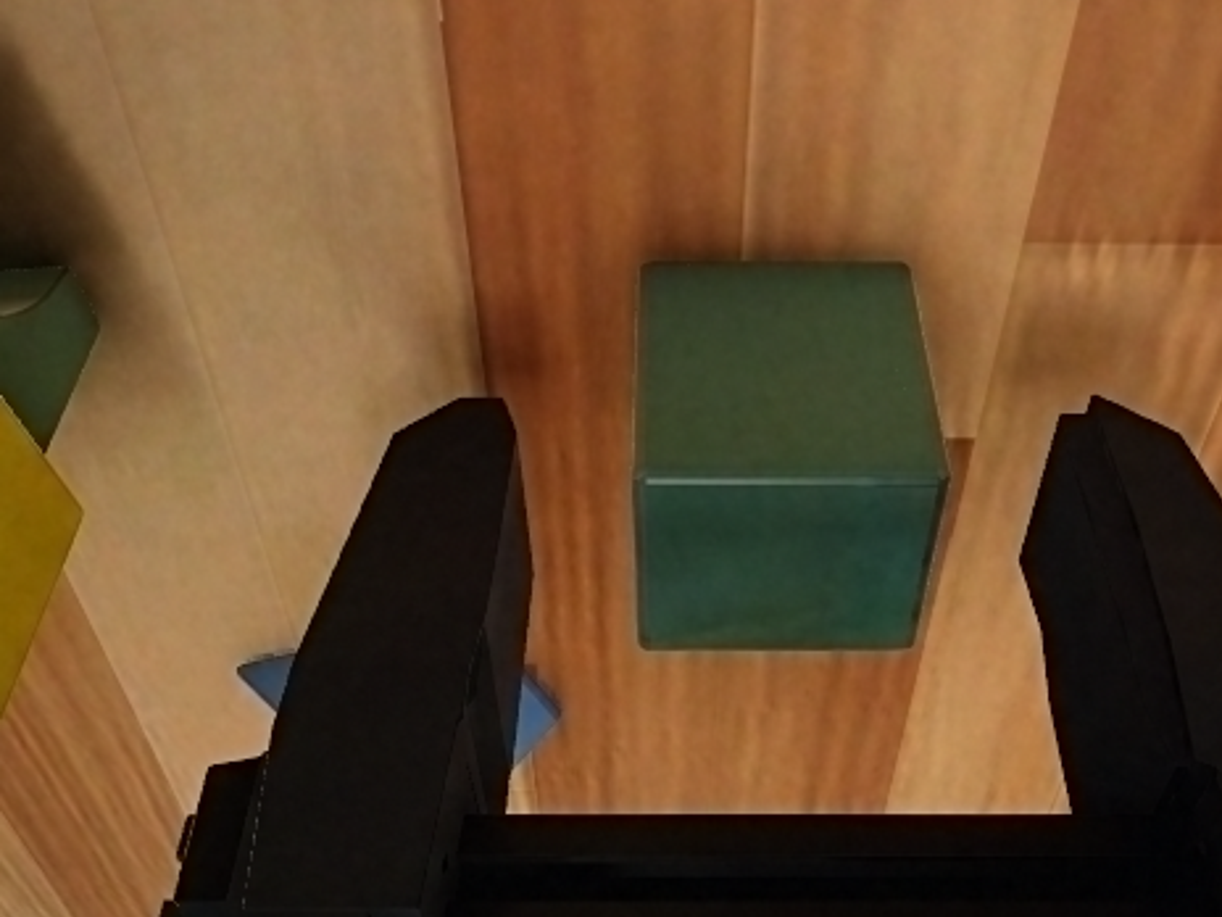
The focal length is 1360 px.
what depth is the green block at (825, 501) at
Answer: 4.9 inches.
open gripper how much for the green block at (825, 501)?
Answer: 1.1 inches.
